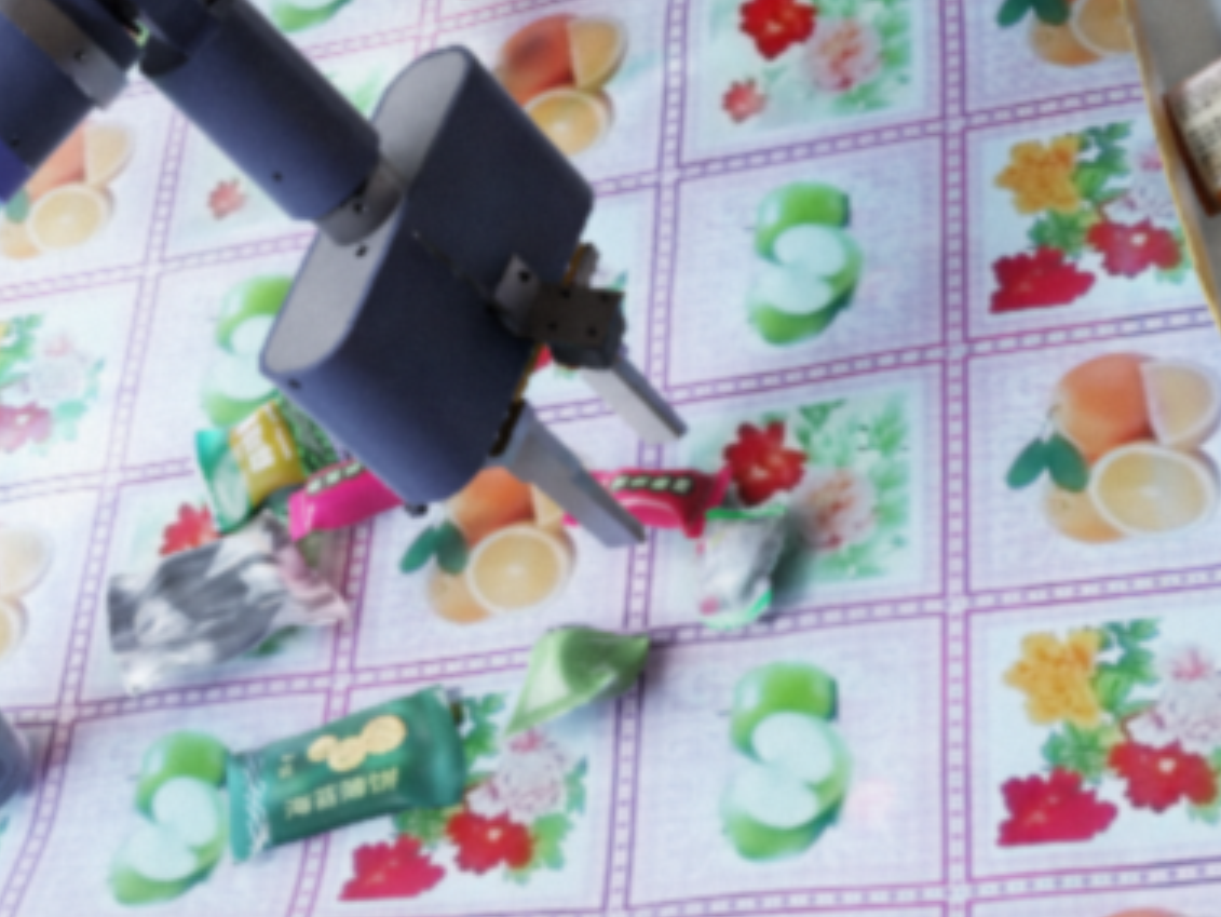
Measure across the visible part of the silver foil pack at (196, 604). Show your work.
Physical size ≈ 8.8 cm
Edge pixels: (109, 638), (306, 563)
Apparent size = √((306 - 109)² + (638 - 563)²) = 211 px
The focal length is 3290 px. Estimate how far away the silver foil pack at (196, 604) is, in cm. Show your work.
Distance = focal length × physical size / apparent size = 3290 × 8.8 / 211 = 137.2 cm
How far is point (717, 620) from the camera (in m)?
1.27
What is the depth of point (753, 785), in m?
1.22
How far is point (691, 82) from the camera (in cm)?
147.5
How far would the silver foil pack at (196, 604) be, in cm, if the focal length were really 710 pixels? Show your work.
Distance = focal length × physical size / apparent size = 710 × 8.8 / 211 = 29.6 cm
